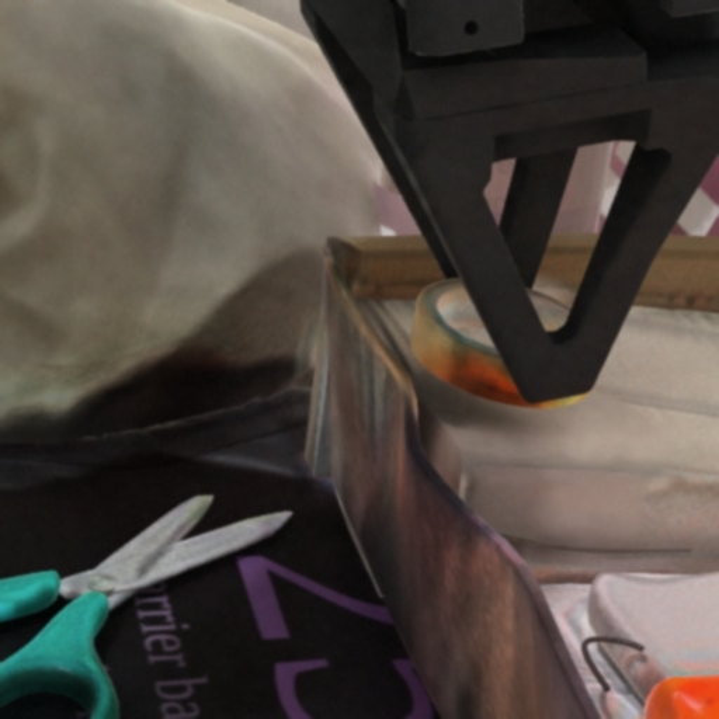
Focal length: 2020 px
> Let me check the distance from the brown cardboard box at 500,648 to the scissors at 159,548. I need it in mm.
Best guess: 112 mm.
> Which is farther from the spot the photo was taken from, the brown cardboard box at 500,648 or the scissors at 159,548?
Probably the scissors.
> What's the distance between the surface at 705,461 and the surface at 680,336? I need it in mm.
My estimate is 70 mm.
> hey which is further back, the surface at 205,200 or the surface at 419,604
The surface at 205,200 is deeper.
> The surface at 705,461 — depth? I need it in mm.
The camera is 426 mm from the surface at 705,461.
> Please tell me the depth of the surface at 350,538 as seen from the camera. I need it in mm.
474 mm.
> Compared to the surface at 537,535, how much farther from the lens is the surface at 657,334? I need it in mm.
The surface at 657,334 is 74 mm farther back.
